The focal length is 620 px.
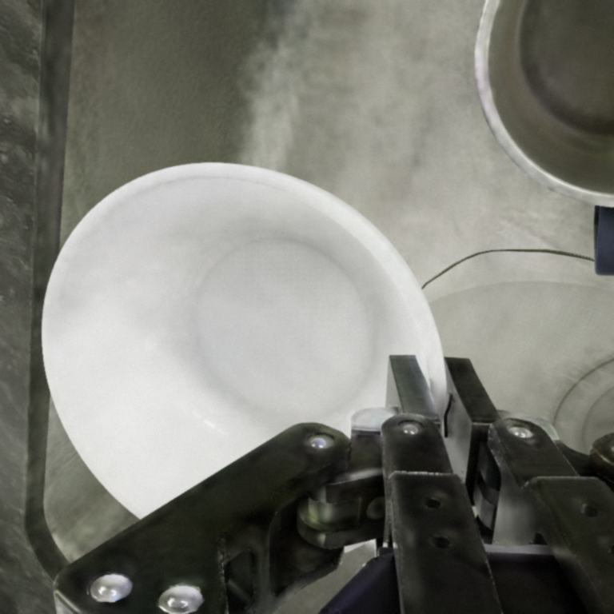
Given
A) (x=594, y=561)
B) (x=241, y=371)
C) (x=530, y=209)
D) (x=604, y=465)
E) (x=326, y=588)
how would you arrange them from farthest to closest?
(x=326, y=588)
(x=530, y=209)
(x=241, y=371)
(x=604, y=465)
(x=594, y=561)

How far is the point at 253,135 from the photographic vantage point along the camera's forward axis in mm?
316

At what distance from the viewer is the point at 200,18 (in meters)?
0.251

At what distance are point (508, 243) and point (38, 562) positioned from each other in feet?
0.886

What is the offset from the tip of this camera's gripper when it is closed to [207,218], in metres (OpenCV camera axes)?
(-0.063, -0.050, 0.025)

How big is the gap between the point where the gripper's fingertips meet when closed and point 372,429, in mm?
41

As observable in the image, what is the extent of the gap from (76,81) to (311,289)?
0.342ft

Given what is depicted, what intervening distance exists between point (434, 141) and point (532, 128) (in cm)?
7.5

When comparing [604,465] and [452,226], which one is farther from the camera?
[452,226]

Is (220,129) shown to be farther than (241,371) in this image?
Yes

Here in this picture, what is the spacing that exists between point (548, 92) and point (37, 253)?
0.693 ft

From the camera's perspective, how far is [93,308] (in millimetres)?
194

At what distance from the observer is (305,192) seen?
14.7cm

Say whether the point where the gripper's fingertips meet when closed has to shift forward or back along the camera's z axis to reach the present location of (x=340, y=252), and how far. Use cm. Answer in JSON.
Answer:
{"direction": "forward", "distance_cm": 2.4}

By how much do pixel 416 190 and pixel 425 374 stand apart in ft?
0.516

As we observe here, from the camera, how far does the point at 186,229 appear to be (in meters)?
0.196

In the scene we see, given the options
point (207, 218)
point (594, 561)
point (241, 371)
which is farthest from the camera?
point (241, 371)

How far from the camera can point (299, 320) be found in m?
0.208

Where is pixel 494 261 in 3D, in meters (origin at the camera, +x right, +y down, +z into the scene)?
(0.092, -0.022, 0.305)

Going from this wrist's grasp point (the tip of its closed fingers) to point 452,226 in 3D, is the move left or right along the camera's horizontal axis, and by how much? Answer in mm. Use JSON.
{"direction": "right", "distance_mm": 40}

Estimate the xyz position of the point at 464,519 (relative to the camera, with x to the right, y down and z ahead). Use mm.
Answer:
(23, 31, 90)

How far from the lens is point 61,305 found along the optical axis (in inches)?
7.16

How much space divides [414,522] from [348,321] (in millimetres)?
116

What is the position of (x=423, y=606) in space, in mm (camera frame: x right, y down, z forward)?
(14, 36, 75)

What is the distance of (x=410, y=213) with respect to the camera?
1.017ft

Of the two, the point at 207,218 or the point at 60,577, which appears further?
the point at 207,218

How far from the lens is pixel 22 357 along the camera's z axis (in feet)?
0.781
